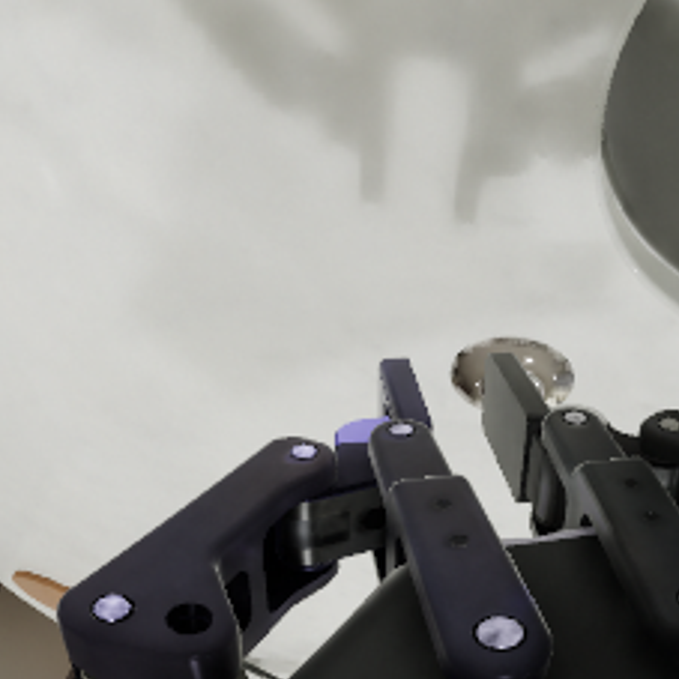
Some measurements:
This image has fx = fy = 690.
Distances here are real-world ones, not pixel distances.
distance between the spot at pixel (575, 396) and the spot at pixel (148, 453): 0.245 meters.
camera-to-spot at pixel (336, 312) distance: 0.255 meters.
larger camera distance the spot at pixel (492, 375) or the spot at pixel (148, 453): The spot at pixel (148, 453).
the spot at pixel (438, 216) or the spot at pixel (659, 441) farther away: The spot at pixel (438, 216).
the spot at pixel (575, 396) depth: 0.259 meters.
